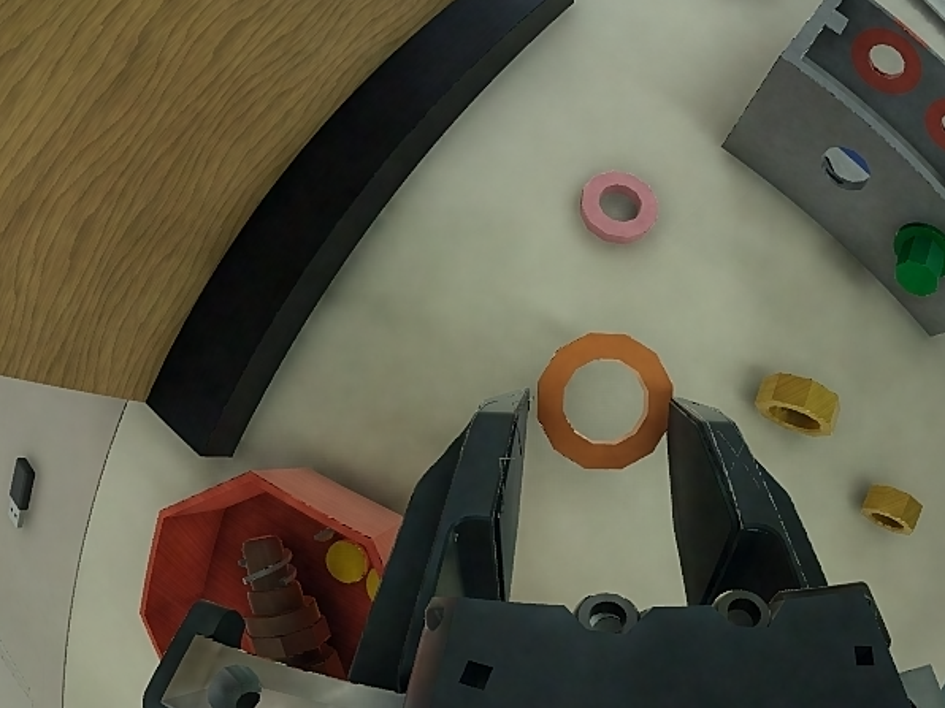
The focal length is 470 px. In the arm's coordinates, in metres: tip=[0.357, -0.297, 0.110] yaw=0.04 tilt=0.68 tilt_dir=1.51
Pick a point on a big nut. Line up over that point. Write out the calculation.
Big nut: at (787, 403)
Spot straight below the gripper: (581, 403)
Gap right in the picture ≈ 0.060 m
Gap up in the picture ≈ 0.001 m
Picture right, in the arm's axes = (cos(yaw), sin(yaw)) = (cos(0.04), sin(0.04)) = (0.999, 0.040)
Picture up, in the arm's axes = (-sin(yaw), cos(yaw)) = (-0.040, 0.999)
Move = gap right · picture right + gap up · picture up = 0.060 · (0.999, 0.040) + 0.001 · (-0.040, 0.999) = (0.060, 0.003) m
Goal = tip + move = (0.357, -0.297) + (0.060, 0.003) = (0.417, -0.294) m
Length of the move = √(0.060² + 0.003²) = 0.060 m
Lined up to begin with (within 0.02 m)? 0.060 ≥ 0.02, so no
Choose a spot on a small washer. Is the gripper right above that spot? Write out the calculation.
Small washer: at (606, 227)
Spot straight below the gripper: (581, 403)
Gap right in the picture ≈ 0.005 m
Gap up in the picture ≈ 0.060 m
Picture right, in the arm's axes = (cos(yaw), sin(yaw)) = (cos(0.04), sin(0.04)) = (0.999, 0.040)
Picture up, in the arm's axes = (-sin(yaw), cos(yaw)) = (-0.040, 0.999)
Move = gap right · picture right + gap up · picture up = 0.005 · (0.999, 0.040) + 0.060 · (-0.040, 0.999) = (0.003, 0.060) m
Goal = tip + move = (0.357, -0.297) + (0.003, 0.060) = (0.360, -0.237) m
Length of the move = √(0.003² + 0.060²) = 0.060 m
Lined up (within 0.02 m)? 0.060 ≥ 0.02, so no
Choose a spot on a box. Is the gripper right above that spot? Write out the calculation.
Box: at (814, 149)
Spot straight below the gripper: (581, 403)
Gap right in the picture ≈ 0.080 m
Gap up in the picture ≈ 0.092 m
Picture right, in the arm's axes = (cos(yaw), sin(yaw)) = (cos(0.04), sin(0.04)) = (0.999, 0.040)
Picture up, in the arm's axes = (-sin(yaw), cos(yaw)) = (-0.040, 0.999)
Move = gap right · picture right + gap up · picture up = 0.080 · (0.999, 0.040) + 0.092 · (-0.040, 0.999) = (0.076, 0.095) m
Goal = tip + move = (0.357, -0.297) + (0.076, 0.095) = (0.433, -0.202) m
Length of the move = √(0.076² + 0.095²) = 0.122 m
Lined up (within 0.02 m)? 0.122 ≥ 0.02, so no
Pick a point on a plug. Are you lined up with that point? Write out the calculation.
Plug: at (920, 241)
Spot straight below the gripper: (581, 403)
Gap right in the picture ≈ 0.117 m
Gap up in the picture ≈ 0.059 m
Picture right, in the arm's axes = (cos(yaw), sin(yaw)) = (cos(0.04), sin(0.04)) = (0.999, 0.040)
Picture up, in the arm's axes = (-sin(yaw), cos(yaw)) = (-0.040, 0.999)
Move = gap right · picture right + gap up · picture up = 0.117 · (0.999, 0.040) + 0.059 · (-0.040, 0.999) = (0.115, 0.064) m
Goal = tip + move = (0.357, -0.297) + (0.115, 0.064) = (0.472, -0.233) m
Length of the move = √(0.115² + 0.064²) = 0.132 m
Lined up (within 0.02 m)? 0.132 ≥ 0.02, so no
